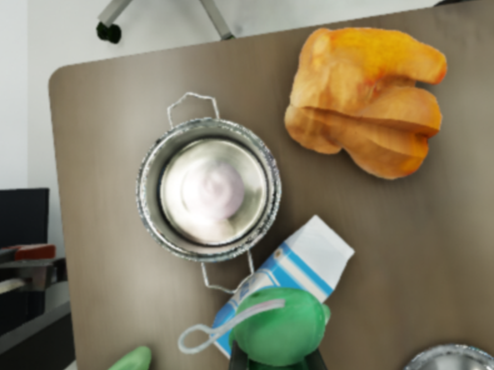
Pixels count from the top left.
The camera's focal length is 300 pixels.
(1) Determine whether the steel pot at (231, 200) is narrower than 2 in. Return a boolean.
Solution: False
